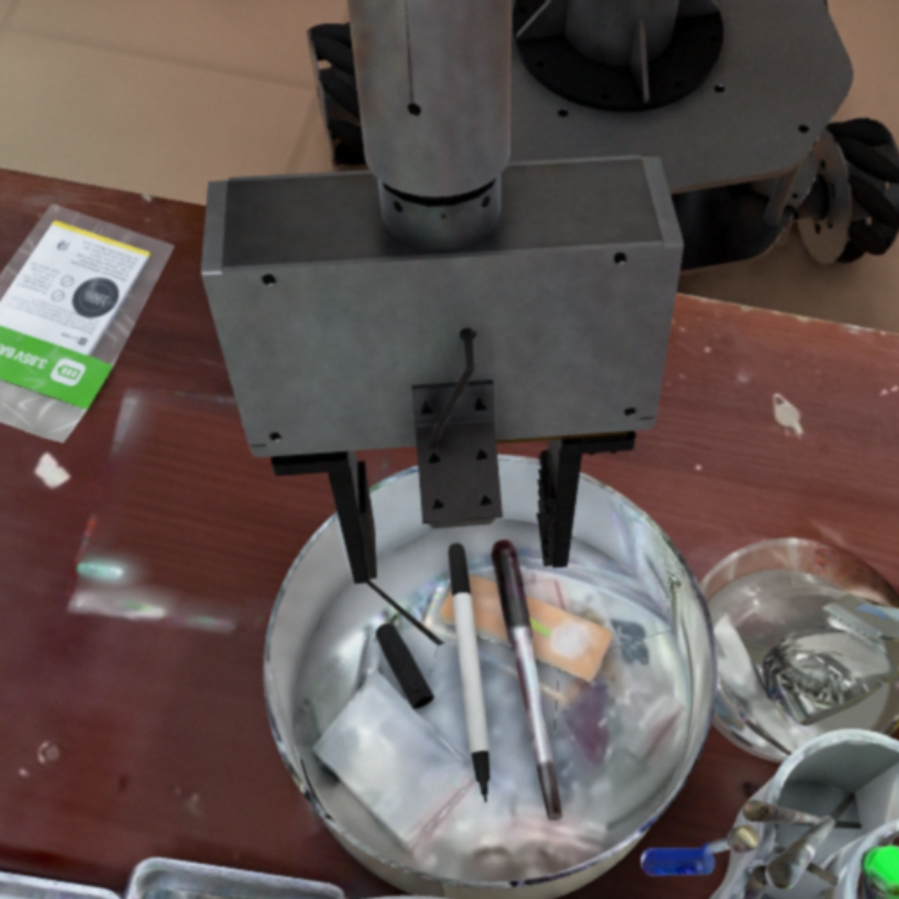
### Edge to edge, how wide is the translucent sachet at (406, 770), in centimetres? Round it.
Roughly 5 cm.

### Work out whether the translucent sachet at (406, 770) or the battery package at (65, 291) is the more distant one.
It would be the battery package.

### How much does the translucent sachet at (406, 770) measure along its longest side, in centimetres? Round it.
About 7 cm.

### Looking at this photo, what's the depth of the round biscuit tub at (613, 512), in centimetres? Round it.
That's 57 cm.

